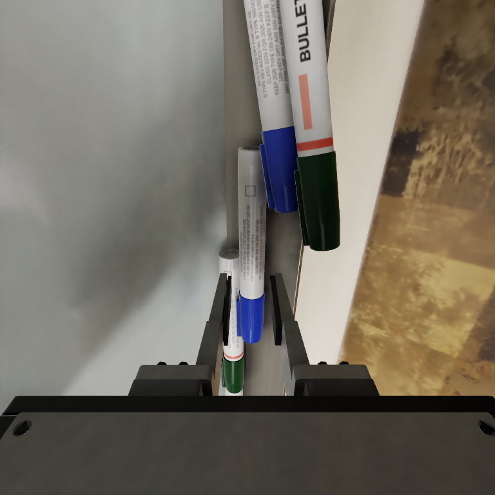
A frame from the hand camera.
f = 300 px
Robot, how far forward along the tool axis is the marker near (252, 160) from your fingertips in centimeters?
0.7 cm.
From where the fingers are now, what move reaches the point at (217, 203)? Give all three directions.
Options: 2.1 cm to the left; 4.1 cm down; 2.8 cm forward | 2.1 cm to the right; 4.1 cm up; 2.8 cm forward | 2.1 cm to the right; 4.1 cm down; 2.8 cm forward | 2.1 cm to the left; 4.1 cm up; 2.8 cm forward
2.1 cm to the left; 4.1 cm up; 2.8 cm forward
How far ahead of your fingertips is the point at (225, 218), counting only the way the gripper faces?
Options: 3.6 cm | 2.0 cm
3.6 cm
Should the gripper go up or down in the onboard camera view so it's aimed squarely at the marker near (252, 160)?
Options: down | up
up
Which gripper-frame move puts the fingers right at the point at (258, 232)?
Options: 0.4 cm to the right; 3.1 cm down; 0.8 cm forward | 0.4 cm to the right; 3.1 cm up; 0.8 cm forward
0.4 cm to the right; 3.1 cm up; 0.8 cm forward
Left or right: where is the point at (225, 218) relative to the jaws?
Options: left | right
left
